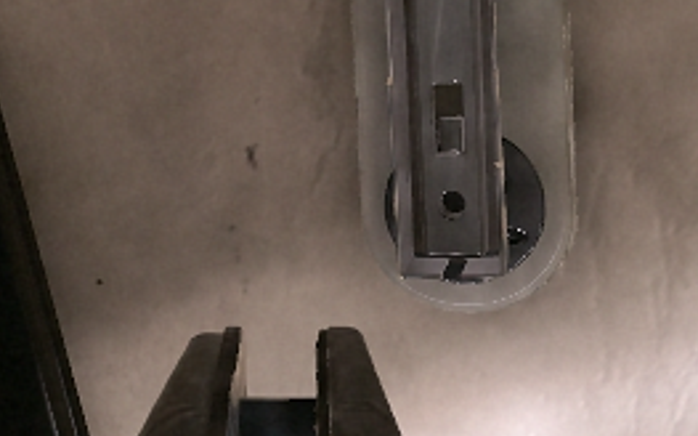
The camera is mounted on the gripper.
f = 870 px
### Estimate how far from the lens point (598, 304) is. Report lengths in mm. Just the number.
161

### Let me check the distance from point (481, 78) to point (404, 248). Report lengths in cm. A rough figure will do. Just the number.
3

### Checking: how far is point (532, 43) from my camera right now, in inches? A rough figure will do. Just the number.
6

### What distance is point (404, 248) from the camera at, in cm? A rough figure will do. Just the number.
13

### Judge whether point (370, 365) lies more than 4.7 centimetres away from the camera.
Yes

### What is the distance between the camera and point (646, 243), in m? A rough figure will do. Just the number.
0.16

